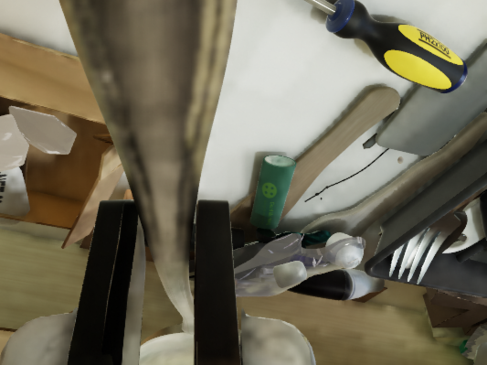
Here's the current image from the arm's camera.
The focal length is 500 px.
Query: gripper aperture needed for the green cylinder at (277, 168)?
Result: roughly 1.0 inches
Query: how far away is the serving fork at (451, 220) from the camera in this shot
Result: roughly 17.5 inches
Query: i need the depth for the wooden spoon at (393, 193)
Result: roughly 17.0 inches
